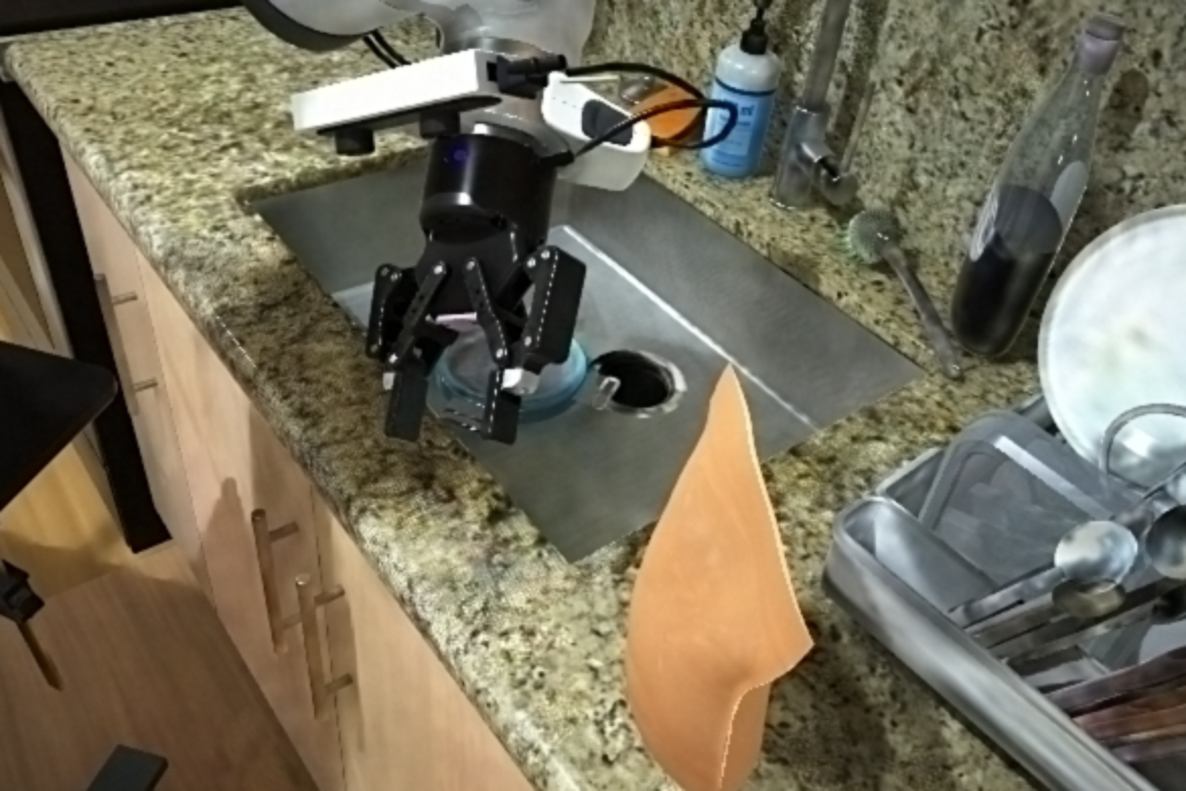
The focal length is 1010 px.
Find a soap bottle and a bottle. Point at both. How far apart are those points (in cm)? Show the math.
Soap bottle: pixel (740, 72), depth ≈ 97.8 cm
Bottle: pixel (1008, 254), depth ≈ 79.4 cm
Offset in the image plane ≈ 27.8 cm
Depth offset = 97.8 - 79.4 = 18.4 cm
Distance = √(offset in the image plane² + depth offset²) = √(27.8² + 18.4²) = 33.3 cm
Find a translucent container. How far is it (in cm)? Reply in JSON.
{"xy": [1004, 491], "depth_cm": 53.2}
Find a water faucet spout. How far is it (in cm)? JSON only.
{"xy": [834, 3], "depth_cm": 89.6}
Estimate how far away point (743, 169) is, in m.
1.044
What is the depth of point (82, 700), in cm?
141.4
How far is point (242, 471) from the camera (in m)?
0.994
